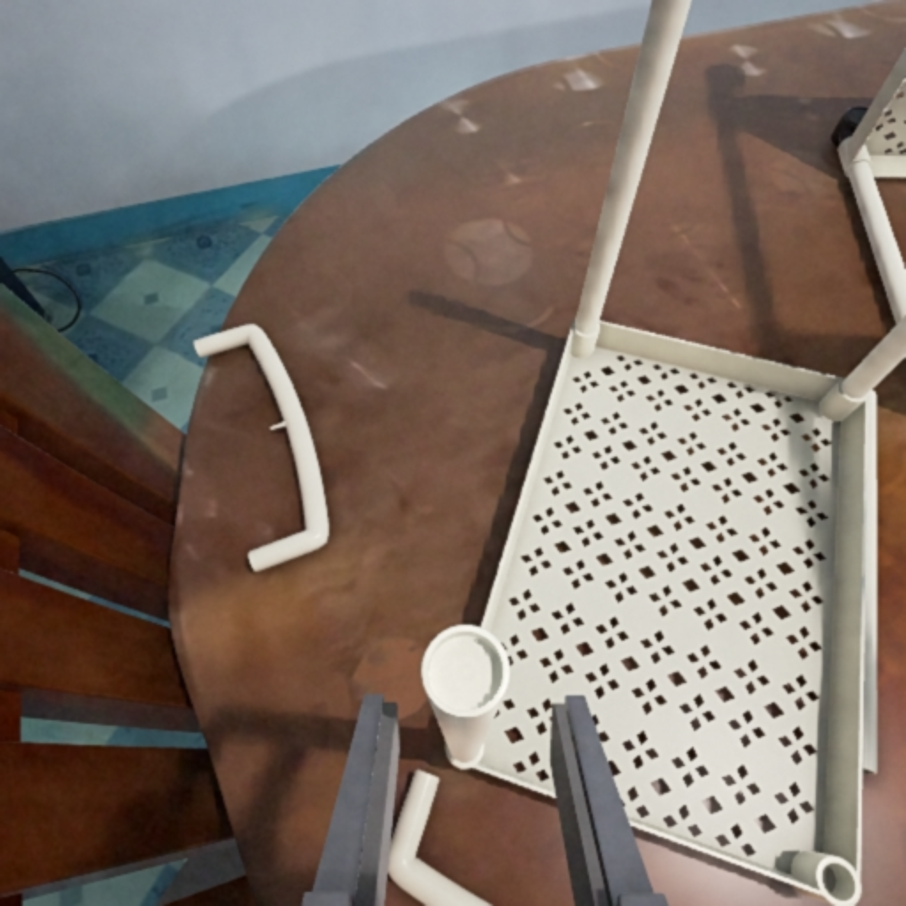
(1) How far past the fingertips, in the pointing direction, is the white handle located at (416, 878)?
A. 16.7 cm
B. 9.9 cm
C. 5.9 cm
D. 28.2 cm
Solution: B.
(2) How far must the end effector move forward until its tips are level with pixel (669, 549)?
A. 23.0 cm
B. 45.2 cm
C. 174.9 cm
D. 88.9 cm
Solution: A.
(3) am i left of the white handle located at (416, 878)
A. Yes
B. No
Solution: B.
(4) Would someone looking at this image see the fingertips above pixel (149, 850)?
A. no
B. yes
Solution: B.
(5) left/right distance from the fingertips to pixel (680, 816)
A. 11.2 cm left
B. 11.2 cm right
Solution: B.
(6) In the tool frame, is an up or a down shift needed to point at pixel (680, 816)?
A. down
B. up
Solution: A.
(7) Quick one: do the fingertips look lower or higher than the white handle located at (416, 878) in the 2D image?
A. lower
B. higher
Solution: B.
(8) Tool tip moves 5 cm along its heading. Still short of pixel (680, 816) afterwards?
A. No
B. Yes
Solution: B.
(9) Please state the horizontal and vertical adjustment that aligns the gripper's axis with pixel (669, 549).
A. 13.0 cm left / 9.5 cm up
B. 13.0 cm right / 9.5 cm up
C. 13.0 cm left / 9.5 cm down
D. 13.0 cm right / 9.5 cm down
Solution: D.
